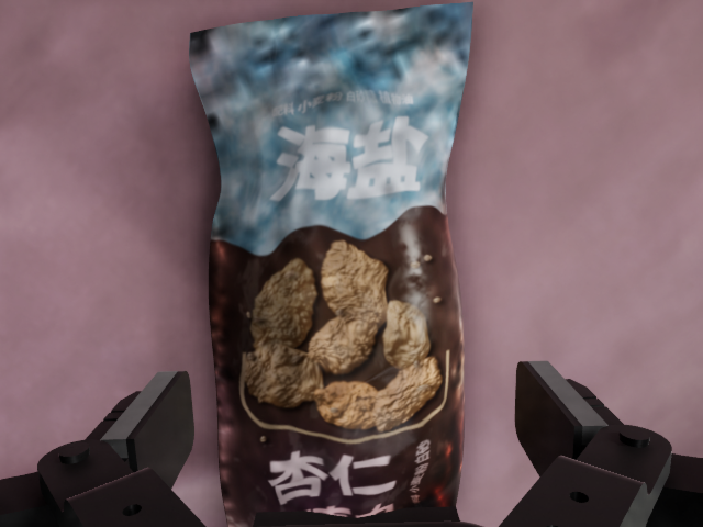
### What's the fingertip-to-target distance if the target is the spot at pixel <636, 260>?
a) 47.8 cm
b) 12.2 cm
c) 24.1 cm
b)

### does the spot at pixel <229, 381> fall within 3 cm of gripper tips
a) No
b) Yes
a)

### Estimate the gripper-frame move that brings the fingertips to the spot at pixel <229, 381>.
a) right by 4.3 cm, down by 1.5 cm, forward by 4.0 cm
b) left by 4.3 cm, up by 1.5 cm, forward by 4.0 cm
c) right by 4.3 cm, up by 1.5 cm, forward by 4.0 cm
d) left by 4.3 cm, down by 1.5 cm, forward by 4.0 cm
d)

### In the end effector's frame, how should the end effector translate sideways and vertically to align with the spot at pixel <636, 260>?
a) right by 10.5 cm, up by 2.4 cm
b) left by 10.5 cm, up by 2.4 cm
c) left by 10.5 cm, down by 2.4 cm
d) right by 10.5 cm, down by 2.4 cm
a)

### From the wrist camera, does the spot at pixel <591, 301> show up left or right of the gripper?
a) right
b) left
a)

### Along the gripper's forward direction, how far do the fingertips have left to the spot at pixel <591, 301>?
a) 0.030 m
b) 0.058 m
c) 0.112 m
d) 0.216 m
b)

